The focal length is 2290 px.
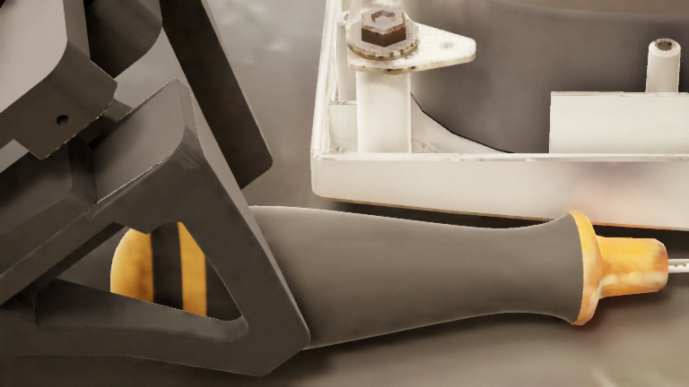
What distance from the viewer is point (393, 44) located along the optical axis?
19.52 inches

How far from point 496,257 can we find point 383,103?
4.3cm

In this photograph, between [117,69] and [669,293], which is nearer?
[117,69]

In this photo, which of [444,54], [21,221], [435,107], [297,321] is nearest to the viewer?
[21,221]

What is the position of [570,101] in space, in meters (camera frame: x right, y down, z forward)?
(0.049, -0.020, 0.497)

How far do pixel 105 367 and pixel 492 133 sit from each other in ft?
0.348

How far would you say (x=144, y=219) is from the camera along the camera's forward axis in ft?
1.373

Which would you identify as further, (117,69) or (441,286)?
(441,286)

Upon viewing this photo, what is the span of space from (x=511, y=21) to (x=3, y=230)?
0.142m

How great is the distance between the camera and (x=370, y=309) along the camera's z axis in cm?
48.6

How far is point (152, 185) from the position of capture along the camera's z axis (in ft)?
1.348

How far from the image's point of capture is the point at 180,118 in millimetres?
412

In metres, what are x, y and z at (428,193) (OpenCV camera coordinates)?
(0.019, 0.000, 0.506)

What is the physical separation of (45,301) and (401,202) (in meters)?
0.098

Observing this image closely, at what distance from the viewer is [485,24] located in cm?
51.1

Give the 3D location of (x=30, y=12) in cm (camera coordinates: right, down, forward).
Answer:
(-5.6, -3.2, 40.8)

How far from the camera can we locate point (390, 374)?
49.6 centimetres

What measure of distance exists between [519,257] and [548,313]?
0.016 metres

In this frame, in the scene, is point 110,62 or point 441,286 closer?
point 110,62

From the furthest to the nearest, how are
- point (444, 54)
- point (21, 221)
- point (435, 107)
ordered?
point (435, 107)
point (444, 54)
point (21, 221)

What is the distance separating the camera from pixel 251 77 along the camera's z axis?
57.5 cm

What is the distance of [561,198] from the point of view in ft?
1.658

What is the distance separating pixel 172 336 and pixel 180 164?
0.059 meters
